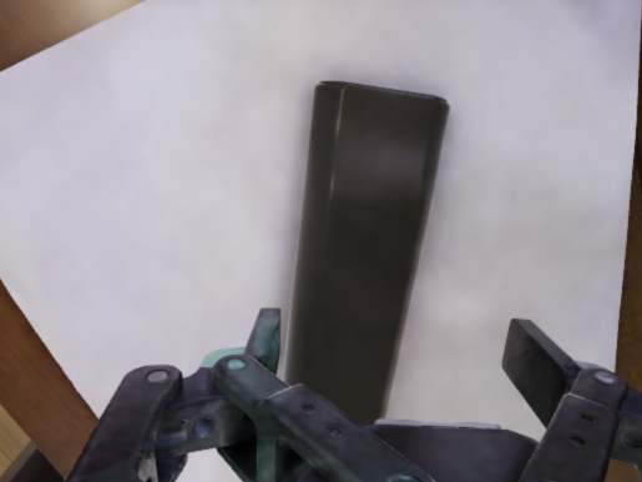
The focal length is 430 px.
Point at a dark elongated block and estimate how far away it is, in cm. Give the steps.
Pixel: (350, 277)
Endpoints: (296, 243), (418, 264)
Size in pixels = √((418 − 296)² + (264 − 243)²) = 124 px
Real size ≈ 5.2 cm
Distance from the camera = focal length × real size / size in pixels = 430 × 5.2 / 124 = 18.0 cm
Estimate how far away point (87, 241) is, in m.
0.188
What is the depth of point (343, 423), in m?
0.086
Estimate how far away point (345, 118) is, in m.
0.160
